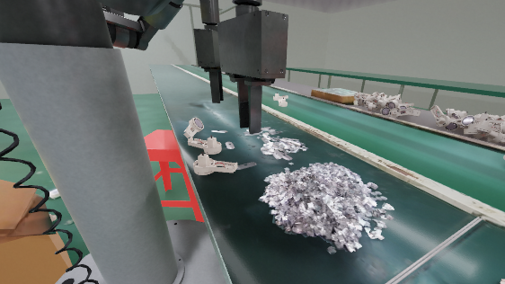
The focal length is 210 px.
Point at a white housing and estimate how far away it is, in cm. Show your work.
Pixel: (208, 168)
Edge pixels: (193, 163), (236, 163)
Apparent span = 236 - 193 = 43 px
Physical span ≈ 9.4 cm
Depth = focal length · physical span / apparent span = 210 · 9.4 / 43 = 45.9 cm
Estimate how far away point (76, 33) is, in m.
0.303
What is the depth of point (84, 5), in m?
0.305
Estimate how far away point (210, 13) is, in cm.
52.9
